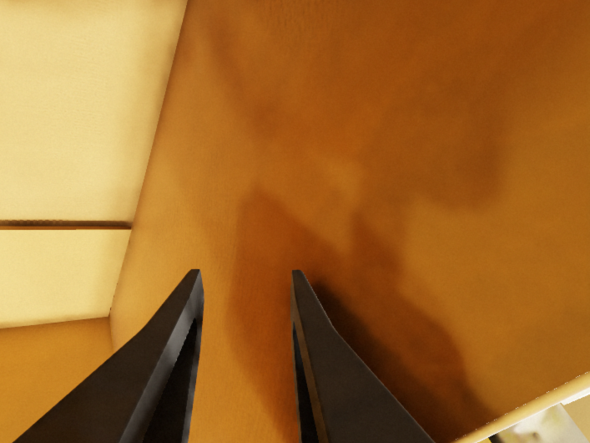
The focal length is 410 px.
end effector tip to the surface at (238, 22) distance: 117 mm
end effector tip to the surface at (385, 3) distance: 88 mm
end effector tip to the surface at (281, 222) distance: 26 mm
